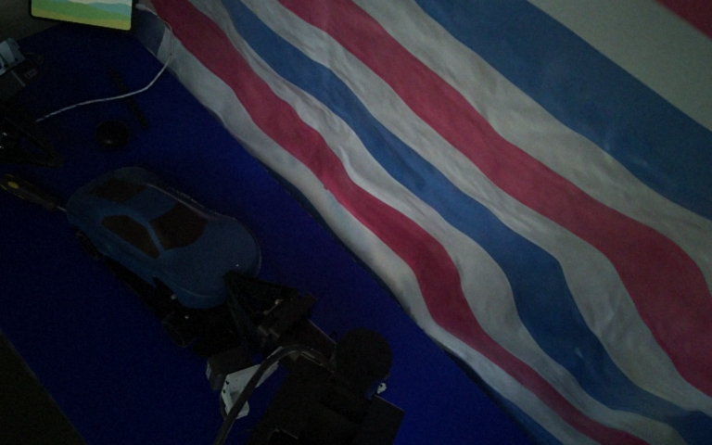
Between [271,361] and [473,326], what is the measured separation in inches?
17.46

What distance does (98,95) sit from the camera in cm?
109.5

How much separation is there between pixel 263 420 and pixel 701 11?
0.41 metres

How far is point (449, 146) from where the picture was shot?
78.6 cm

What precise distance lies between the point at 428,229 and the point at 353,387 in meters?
0.29

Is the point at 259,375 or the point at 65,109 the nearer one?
the point at 259,375

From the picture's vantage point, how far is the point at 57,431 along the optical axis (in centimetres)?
153.4

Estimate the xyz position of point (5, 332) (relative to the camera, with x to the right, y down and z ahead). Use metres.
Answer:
(-0.410, 0.128, 0.875)

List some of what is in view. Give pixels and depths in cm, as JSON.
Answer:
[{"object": "white charging cable", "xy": [142, 6], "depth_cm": 115.5}, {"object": "screwdriver", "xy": [35, 193], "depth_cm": 96.1}]

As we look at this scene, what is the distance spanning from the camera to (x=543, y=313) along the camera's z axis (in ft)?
2.63

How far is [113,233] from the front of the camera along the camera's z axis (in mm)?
881

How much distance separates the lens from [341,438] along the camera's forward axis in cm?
55.5

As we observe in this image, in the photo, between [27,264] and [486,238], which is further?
[27,264]

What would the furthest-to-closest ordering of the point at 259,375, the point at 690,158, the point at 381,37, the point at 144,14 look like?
the point at 144,14
the point at 381,37
the point at 690,158
the point at 259,375

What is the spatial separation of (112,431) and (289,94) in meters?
0.47

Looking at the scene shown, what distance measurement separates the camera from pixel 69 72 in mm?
1107

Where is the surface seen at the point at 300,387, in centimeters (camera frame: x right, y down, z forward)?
(-4.0, 12.0, 54.1)

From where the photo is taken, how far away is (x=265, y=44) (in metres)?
0.94
